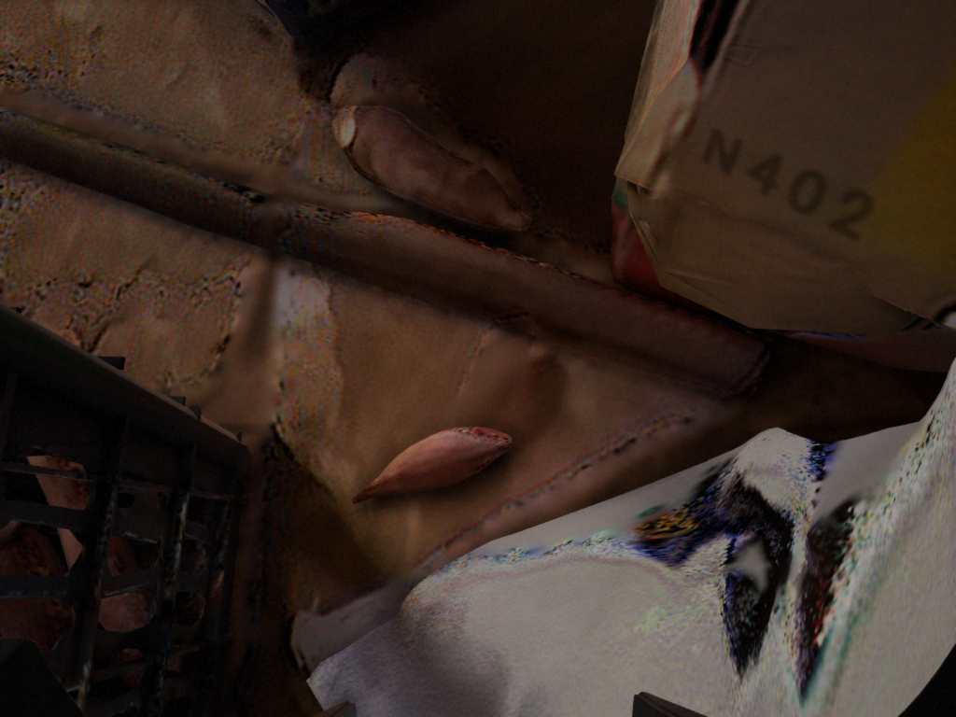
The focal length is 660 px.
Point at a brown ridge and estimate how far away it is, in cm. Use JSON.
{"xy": [386, 251], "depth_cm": 40.4}
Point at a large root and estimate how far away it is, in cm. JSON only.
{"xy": [439, 188], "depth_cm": 39.8}
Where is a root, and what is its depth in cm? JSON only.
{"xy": [484, 444], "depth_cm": 36.5}
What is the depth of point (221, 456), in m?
0.35
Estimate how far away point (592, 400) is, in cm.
39.6
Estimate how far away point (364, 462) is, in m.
0.39
